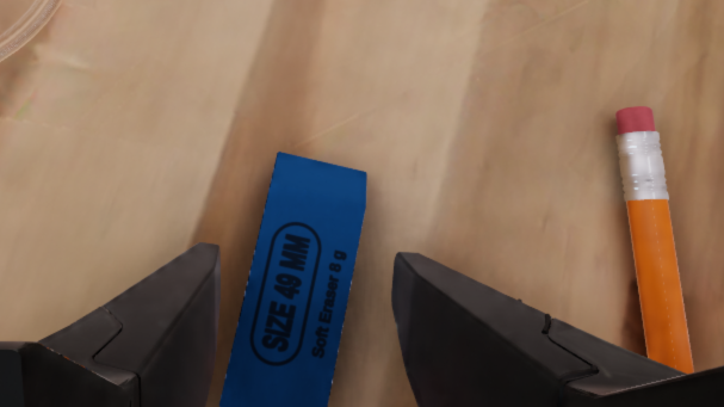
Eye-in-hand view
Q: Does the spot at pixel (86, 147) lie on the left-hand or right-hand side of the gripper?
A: left
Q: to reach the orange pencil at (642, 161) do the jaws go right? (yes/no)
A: yes
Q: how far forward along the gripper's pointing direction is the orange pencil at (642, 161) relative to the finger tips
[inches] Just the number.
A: 0.5
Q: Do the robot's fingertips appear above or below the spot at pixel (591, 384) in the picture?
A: above
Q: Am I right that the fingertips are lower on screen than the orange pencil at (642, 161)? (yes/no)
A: yes
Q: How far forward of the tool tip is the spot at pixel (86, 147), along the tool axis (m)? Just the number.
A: 0.019
